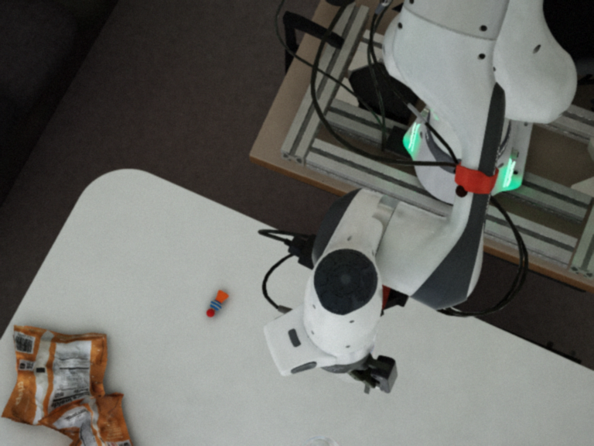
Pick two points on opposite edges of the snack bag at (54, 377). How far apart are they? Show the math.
Physical size ≈ 11.9 cm
Opposite edges: (17, 374), (102, 383)
Size in pixels = √((102 - 17)² + (383 - 374)²) = 85 px
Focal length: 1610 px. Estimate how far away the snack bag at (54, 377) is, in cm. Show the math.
Distance = focal length × physical size / size in pixels = 1610 × 11.9 / 85 = 225.4 cm
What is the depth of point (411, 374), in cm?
229.8
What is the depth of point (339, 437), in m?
2.27
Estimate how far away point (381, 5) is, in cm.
185.7
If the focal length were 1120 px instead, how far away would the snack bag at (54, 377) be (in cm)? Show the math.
Distance = focal length × physical size / size in pixels = 1120 × 11.9 / 85 = 156.8 cm
